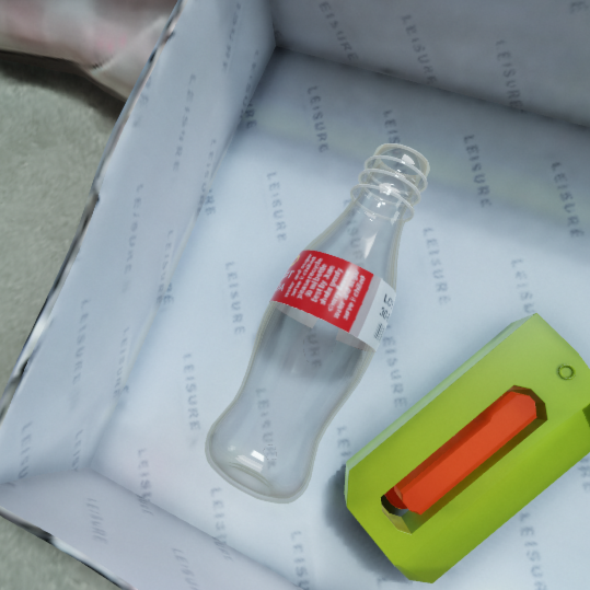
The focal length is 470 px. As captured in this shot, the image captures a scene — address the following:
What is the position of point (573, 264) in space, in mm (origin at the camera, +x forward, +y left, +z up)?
(149, -80, 8)

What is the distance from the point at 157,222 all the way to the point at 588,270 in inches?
5.03

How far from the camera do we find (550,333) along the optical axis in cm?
12.8

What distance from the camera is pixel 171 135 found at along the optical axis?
0.424 feet

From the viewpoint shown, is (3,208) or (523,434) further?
(3,208)

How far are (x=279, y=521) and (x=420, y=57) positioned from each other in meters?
0.15

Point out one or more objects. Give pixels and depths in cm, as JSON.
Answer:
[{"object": "clear plastic bottle", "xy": [245, 443], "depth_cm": 11.4}, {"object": "green cutter", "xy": [477, 425], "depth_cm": 12.6}]

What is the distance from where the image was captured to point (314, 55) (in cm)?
17.1

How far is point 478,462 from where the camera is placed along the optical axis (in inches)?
4.86

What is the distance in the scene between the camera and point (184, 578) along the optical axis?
10.5 cm

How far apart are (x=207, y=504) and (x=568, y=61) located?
16.3 cm

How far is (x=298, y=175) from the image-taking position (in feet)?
0.53

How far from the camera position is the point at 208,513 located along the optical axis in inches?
5.49

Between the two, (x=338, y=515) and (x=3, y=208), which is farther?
(x=3, y=208)

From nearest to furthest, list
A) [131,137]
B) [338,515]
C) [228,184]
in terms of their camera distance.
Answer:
[131,137] < [338,515] < [228,184]

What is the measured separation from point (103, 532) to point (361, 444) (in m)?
0.07

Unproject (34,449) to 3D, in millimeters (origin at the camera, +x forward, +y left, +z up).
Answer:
(113, 69, -40)

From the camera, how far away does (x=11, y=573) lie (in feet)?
0.45
